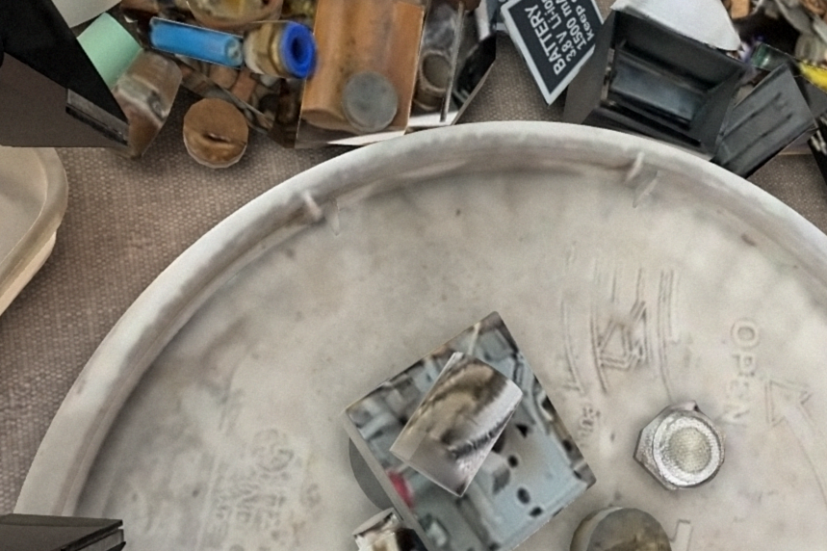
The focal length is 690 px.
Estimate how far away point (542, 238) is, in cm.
32.4
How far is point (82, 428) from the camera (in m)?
0.255
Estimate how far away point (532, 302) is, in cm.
31.9
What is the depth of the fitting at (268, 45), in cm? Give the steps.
Actual span ~ 2.9 cm
Edge pixels: (243, 41), (313, 54)
Apparent span = sqrt((313 - 243)**2 + (54 - 41)**2) = 71 px
Distance = focal length * actual span / apparent span = 690 * 2.9 / 71 = 28.2 cm
